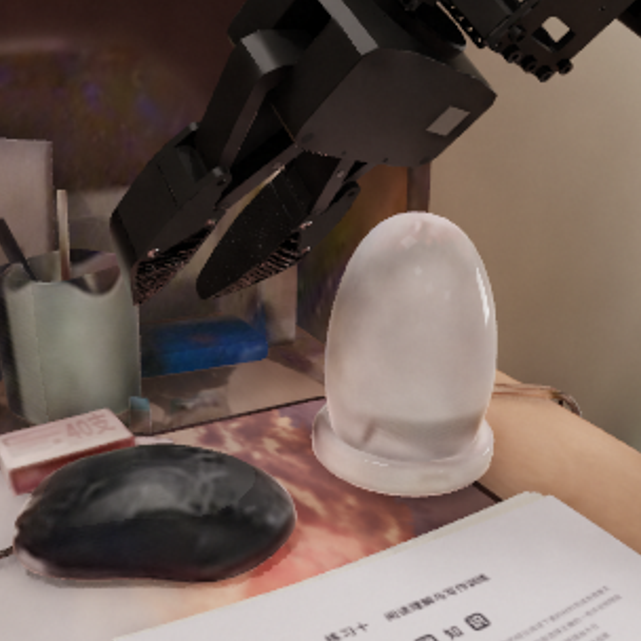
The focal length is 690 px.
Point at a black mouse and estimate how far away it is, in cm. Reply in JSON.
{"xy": [142, 507], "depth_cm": 26.8}
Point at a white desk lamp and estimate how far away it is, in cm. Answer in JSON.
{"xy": [408, 378], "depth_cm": 30.9}
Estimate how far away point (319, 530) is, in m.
0.306
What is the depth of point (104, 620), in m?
0.250
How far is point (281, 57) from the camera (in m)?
0.198
